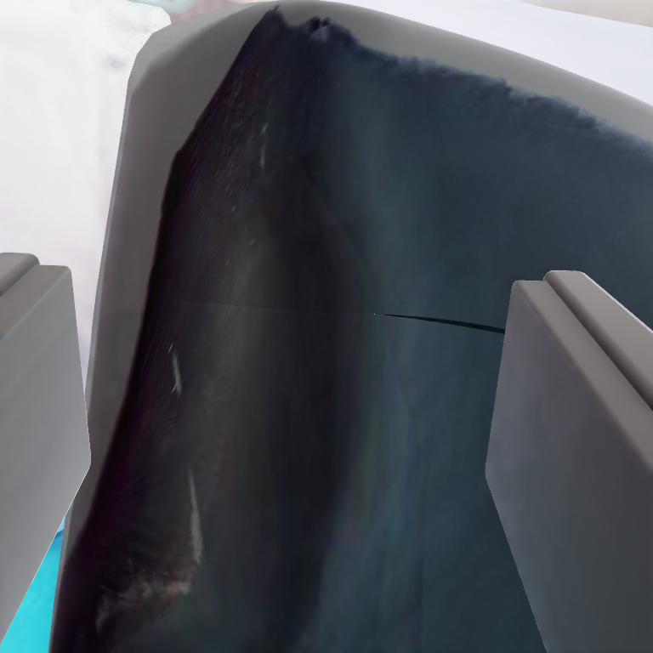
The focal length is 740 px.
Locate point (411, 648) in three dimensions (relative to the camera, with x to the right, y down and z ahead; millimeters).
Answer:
(17, 63, 145)

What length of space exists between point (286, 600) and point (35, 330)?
94 mm

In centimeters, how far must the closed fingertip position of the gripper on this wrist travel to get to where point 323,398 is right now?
7.7

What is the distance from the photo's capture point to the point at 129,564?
0.439ft

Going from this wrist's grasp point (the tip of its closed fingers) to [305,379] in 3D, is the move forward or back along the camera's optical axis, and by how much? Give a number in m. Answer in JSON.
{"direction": "forward", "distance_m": 0.078}

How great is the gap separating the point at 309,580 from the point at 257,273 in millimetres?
65

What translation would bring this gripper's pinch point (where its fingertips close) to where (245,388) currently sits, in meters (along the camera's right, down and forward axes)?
(-0.013, 0.008, 0.075)

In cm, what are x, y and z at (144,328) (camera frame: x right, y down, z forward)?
(-3.8, 0.0, 15.3)

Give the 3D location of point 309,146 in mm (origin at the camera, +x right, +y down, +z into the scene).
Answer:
(-4, -46, 187)

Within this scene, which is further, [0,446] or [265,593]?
[265,593]

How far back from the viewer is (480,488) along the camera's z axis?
15.4cm

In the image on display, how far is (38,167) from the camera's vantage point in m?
0.266

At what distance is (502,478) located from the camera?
7.2cm

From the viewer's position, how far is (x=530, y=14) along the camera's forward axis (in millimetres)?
399

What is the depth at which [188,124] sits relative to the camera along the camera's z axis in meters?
0.192

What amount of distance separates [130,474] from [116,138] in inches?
7.32

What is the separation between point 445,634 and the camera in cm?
14.9

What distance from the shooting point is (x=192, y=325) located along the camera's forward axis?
15.3 centimetres

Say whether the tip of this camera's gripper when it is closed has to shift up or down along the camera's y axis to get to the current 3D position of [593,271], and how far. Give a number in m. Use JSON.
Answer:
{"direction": "up", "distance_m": 0.019}

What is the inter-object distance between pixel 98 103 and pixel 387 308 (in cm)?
19.4

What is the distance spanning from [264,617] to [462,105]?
13.9 cm

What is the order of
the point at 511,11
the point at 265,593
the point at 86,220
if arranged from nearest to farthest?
the point at 265,593 < the point at 86,220 < the point at 511,11

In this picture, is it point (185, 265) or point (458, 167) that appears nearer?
point (185, 265)

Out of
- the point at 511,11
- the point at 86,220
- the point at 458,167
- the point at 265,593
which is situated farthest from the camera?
the point at 511,11

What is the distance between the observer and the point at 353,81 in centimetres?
19.4

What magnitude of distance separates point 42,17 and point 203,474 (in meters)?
0.268

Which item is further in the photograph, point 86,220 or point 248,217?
point 86,220
